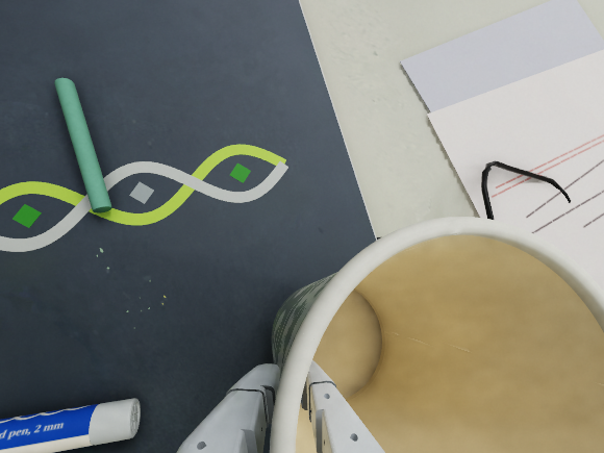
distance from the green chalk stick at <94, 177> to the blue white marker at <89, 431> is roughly 0.125 metres
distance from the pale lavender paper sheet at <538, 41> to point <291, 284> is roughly 0.310 metres
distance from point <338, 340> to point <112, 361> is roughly 0.120 metres
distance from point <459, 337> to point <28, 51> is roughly 0.271 metres
